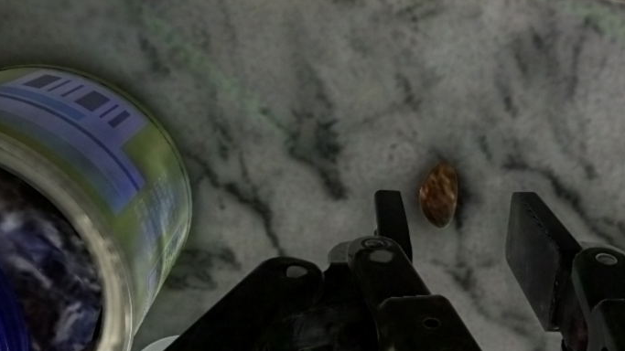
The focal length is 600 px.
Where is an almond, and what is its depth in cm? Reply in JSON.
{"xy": [433, 189], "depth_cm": 18.0}
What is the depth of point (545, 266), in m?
0.140
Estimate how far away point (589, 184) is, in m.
0.188
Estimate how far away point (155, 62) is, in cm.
17.5
